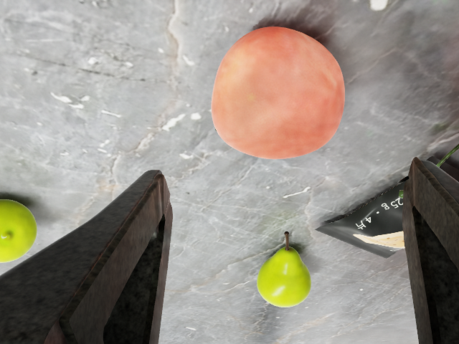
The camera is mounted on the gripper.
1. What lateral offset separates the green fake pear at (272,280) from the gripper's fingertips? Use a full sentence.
Compared with the fingertips, the green fake pear at (272,280) sits off to the side by 0.3cm left.
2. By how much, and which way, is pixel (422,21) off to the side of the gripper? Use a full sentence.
For the fingers to line up with pixel (422,21), the hand should shift 4.6cm right.
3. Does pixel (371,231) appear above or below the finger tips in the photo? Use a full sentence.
Pixel (371,231) appears below the finger tips in the photo.
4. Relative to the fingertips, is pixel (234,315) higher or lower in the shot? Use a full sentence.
In the shot, pixel (234,315) appears lower than the fingertips.
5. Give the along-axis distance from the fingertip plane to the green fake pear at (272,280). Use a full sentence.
The gripper's remaining advance to be level with the green fake pear at (272,280) is 8.3cm.
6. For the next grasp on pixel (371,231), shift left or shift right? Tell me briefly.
To grasp pixel (371,231), the jaws have to slide right.
